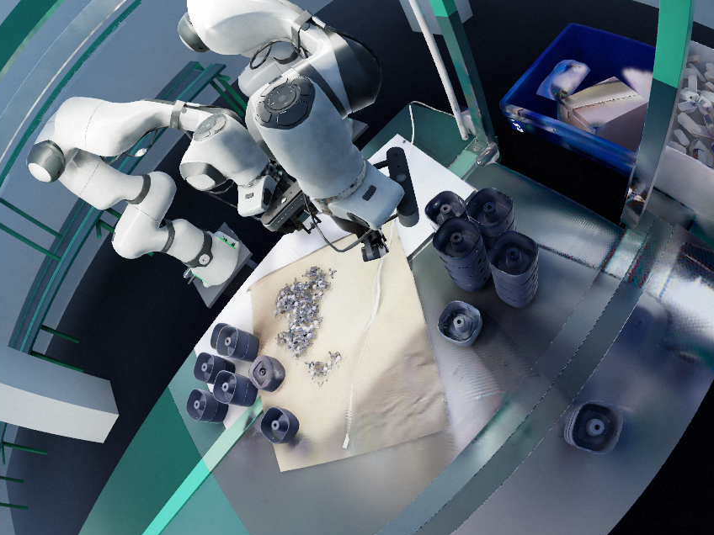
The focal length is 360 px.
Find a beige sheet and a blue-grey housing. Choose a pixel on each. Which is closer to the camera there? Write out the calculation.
Beige sheet: at (375, 368), depth ≈ 78.5 cm
Blue-grey housing: at (463, 320), depth ≈ 71.3 cm
Compare the depths: 71.3 < 78.5
Answer: blue-grey housing
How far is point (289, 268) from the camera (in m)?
0.99
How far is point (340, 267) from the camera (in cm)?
91.8
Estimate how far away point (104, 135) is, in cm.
49.3
